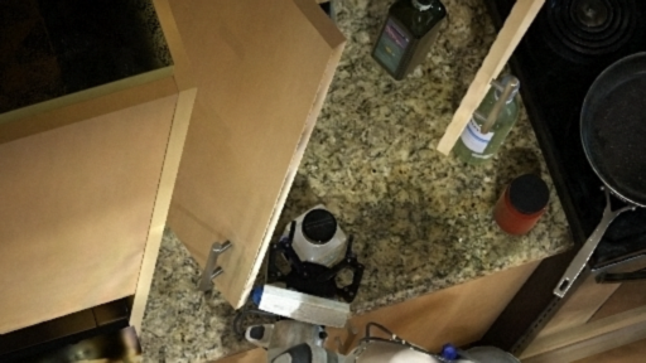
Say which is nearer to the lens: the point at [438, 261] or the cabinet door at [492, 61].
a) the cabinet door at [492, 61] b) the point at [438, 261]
a) the cabinet door at [492, 61]
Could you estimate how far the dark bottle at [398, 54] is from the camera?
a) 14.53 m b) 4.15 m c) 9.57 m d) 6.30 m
b) 4.15 m
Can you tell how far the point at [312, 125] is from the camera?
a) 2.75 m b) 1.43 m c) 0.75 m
a) 2.75 m
